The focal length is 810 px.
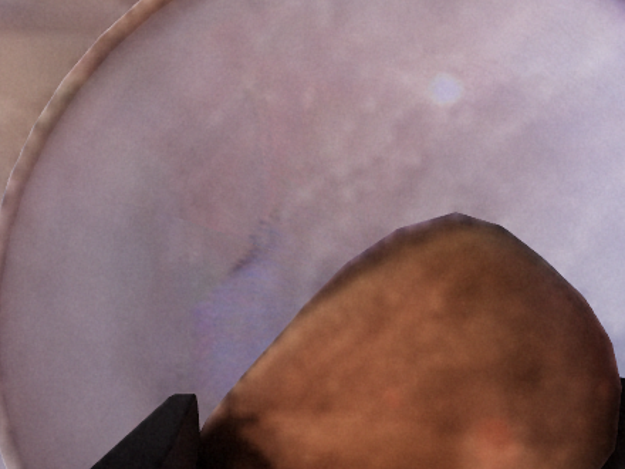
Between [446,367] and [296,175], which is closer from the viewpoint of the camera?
[446,367]

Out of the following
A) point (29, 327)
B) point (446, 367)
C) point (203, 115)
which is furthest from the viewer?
point (203, 115)

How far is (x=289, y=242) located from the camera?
177 millimetres

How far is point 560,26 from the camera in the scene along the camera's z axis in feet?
0.442

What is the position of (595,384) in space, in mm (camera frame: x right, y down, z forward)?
(29, 15, 84)

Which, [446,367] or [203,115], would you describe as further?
[203,115]

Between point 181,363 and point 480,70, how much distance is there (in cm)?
8.4

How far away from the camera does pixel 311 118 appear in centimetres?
16.6

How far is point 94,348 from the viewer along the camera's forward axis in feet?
0.484

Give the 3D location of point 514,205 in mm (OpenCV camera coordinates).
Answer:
(43, -6, 171)

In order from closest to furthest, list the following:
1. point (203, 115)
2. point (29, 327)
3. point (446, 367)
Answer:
point (446, 367) < point (29, 327) < point (203, 115)

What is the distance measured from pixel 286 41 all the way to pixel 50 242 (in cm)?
5.5

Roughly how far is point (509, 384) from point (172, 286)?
9.8 cm

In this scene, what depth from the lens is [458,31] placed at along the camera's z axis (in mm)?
148

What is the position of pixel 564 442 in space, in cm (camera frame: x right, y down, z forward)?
(2.6, 2.1, 8.3)

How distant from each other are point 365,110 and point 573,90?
1.62 inches

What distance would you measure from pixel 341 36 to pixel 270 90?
18mm

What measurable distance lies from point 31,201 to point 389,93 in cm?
7.5

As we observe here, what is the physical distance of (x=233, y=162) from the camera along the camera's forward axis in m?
0.166

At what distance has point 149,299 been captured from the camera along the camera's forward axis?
0.162 metres

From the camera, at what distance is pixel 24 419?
0.127 metres

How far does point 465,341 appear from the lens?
0.270ft

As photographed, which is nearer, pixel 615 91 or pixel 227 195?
pixel 615 91
